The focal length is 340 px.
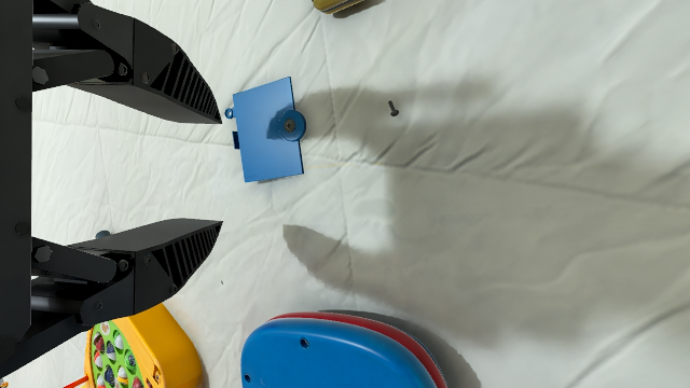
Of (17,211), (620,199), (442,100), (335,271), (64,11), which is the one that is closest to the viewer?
(17,211)

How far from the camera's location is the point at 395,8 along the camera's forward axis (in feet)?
0.494

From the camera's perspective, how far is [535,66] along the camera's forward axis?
0.122m

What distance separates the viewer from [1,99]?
2.45 inches

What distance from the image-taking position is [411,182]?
156mm

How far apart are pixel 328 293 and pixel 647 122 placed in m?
0.158

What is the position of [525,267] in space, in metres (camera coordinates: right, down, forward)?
(0.071, 0.029, 0.132)

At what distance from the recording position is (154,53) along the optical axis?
0.121 m

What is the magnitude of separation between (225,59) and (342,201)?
12.9 cm

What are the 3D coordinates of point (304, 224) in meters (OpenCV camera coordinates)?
(-0.024, 0.018, 0.198)

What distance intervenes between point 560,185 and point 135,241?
0.159m

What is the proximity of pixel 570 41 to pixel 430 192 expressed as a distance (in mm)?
74

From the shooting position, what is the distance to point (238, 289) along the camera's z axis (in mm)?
244

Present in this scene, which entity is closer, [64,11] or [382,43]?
[64,11]

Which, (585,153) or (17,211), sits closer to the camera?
(17,211)

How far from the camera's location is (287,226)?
20.7 cm

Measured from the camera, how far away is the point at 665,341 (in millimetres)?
112
